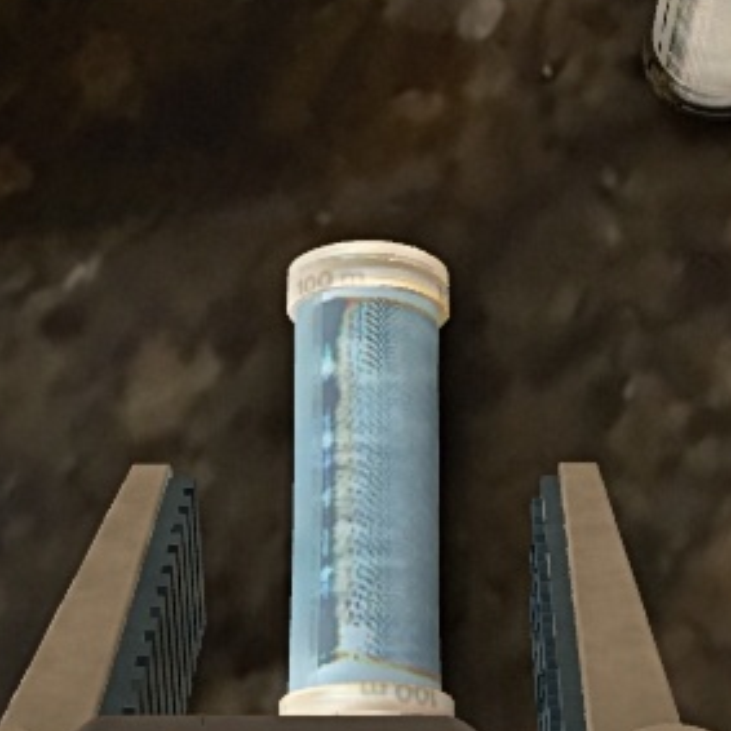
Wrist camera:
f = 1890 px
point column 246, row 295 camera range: 25.3 cm
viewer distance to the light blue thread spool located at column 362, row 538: 22.0 cm
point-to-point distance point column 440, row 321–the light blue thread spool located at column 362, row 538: 3.5 cm
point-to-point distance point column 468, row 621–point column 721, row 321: 5.3 cm
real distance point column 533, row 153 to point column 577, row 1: 2.5 cm
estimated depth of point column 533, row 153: 25.9 cm
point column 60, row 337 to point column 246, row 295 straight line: 2.5 cm
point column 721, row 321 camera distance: 24.9 cm
